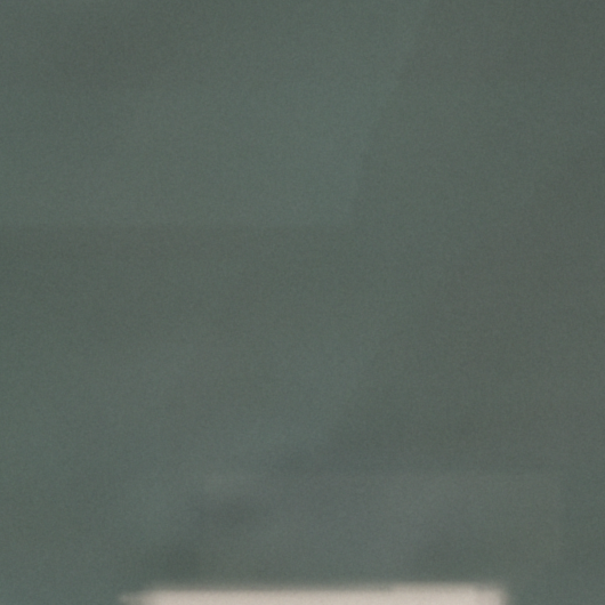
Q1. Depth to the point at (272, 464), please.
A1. 57 millimeters.

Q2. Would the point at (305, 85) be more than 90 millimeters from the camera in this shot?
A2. No.

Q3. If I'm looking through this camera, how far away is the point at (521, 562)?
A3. 63 millimeters.

